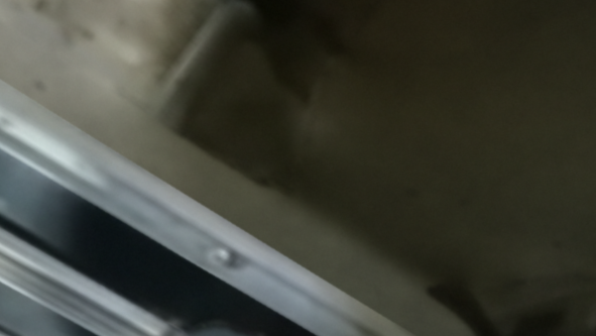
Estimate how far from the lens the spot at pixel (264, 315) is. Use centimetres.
25 cm.
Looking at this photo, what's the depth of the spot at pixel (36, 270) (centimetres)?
24 cm.
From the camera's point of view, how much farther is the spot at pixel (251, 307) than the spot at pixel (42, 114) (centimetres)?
4 cm.
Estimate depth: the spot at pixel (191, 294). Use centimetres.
25 cm.
